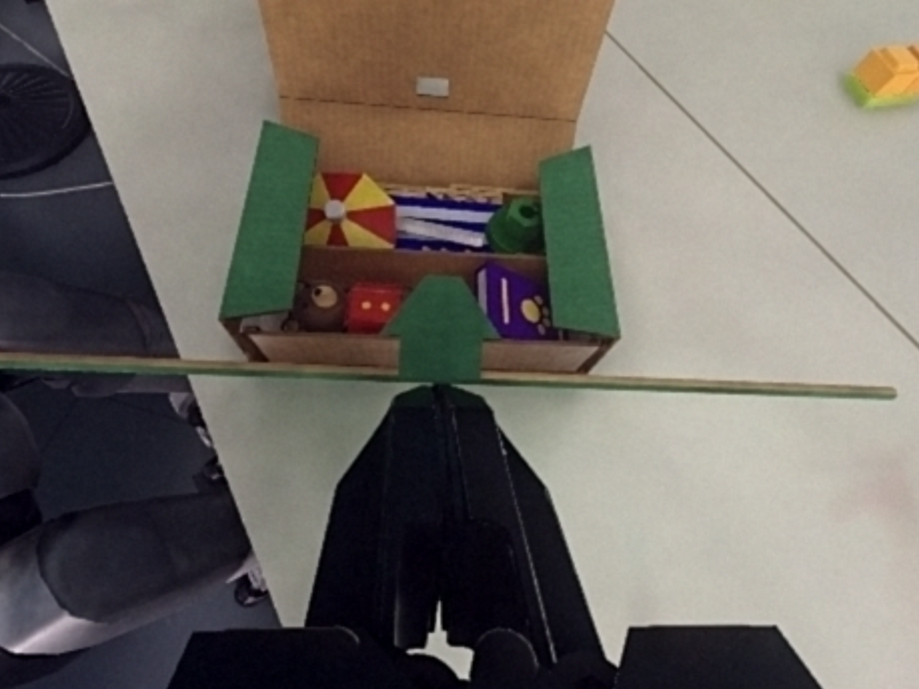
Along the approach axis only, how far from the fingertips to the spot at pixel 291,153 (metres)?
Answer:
The spot at pixel 291,153 is 0.177 metres ahead.
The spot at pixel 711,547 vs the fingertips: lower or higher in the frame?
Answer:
In the frame, the spot at pixel 711,547 appears lower than the fingertips.
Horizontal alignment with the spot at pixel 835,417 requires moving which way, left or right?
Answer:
From what I can see, right.
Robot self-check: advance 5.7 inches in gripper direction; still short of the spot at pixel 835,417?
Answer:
no
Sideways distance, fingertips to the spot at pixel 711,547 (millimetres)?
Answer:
143 millimetres right or so.
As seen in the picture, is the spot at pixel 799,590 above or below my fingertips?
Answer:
The spot at pixel 799,590 appears below the fingertips in the picture.
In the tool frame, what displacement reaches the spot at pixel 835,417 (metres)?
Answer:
It's 0.240 metres right, 0.090 metres down and 0.106 metres forward in the gripper's frame.
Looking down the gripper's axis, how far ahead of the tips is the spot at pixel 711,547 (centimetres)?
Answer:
It's 5.0 centimetres.
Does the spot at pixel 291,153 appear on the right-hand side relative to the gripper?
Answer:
no
